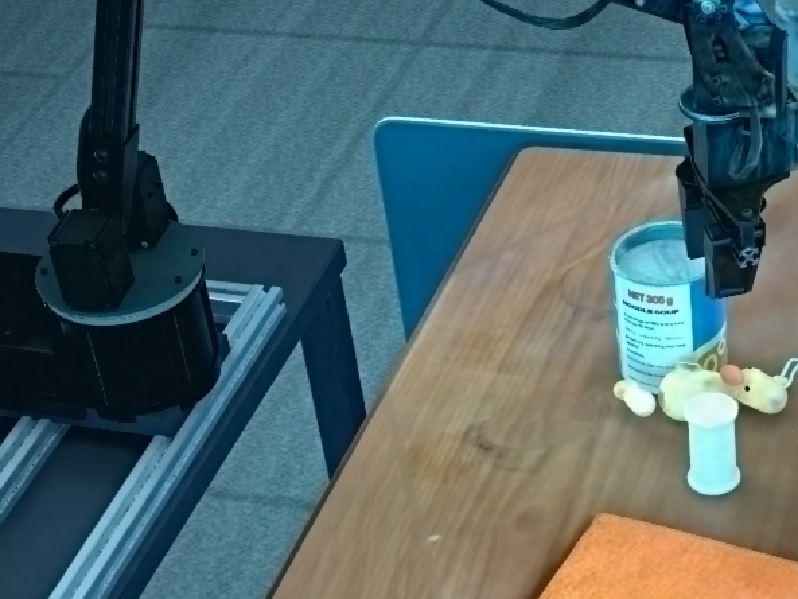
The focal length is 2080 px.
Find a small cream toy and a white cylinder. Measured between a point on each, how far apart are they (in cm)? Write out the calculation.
Small cream toy: at (680, 389), depth ≈ 117.5 cm
White cylinder: at (709, 466), depth ≈ 113.1 cm
Gap in the image plane ≈ 4.6 cm
Depth gap = 117.5 − 113.1 = 4.4 cm
Distance = √(gap in the image plane² + depth gap²) = √(4.6² + 4.4²) = 6.4 cm
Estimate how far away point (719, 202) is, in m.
1.06
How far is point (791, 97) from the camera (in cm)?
105.3
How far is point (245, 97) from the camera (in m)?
2.96
